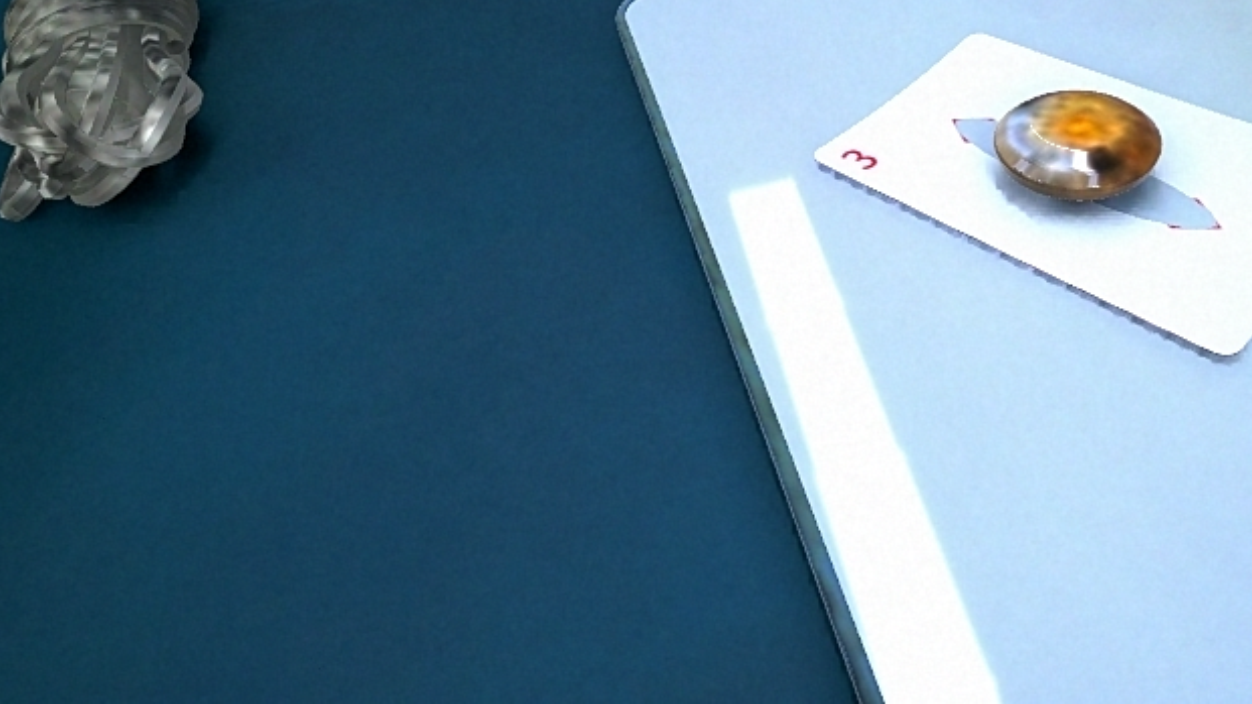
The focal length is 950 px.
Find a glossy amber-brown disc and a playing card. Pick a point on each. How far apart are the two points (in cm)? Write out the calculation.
Glossy amber-brown disc: at (1119, 158), depth ≈ 16.7 cm
Playing card: at (1160, 279), depth ≈ 15.9 cm
Gap across the image ≈ 2.2 cm
Depth gap = 16.7 - 15.9 = 0.8 cm
Straight-line distance = √(gap across the image² + depth gap²) = √(2.2² + 0.8²) = 2.3 cm
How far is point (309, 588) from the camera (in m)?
0.145
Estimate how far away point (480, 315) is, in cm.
18.3
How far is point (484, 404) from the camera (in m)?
0.167
